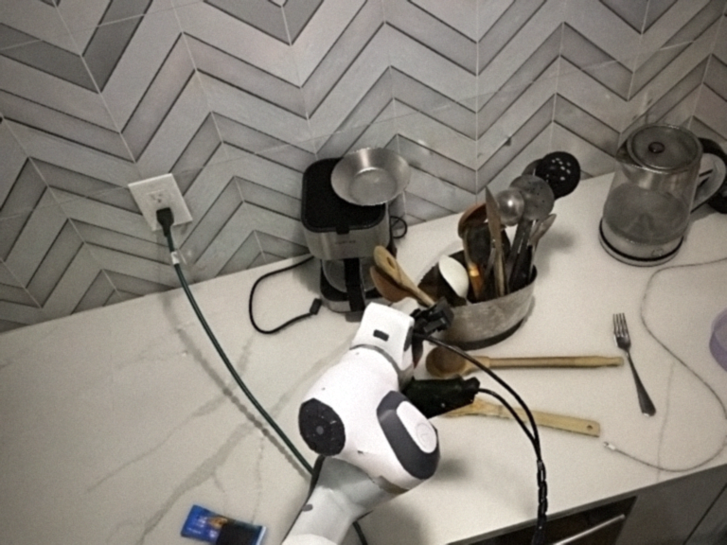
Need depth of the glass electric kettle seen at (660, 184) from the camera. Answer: 1.24 m
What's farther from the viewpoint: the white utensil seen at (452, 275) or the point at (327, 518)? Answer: The white utensil seen at (452, 275)
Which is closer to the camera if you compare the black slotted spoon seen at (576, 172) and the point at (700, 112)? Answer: The black slotted spoon seen at (576, 172)
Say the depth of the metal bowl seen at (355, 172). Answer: 1.28 m
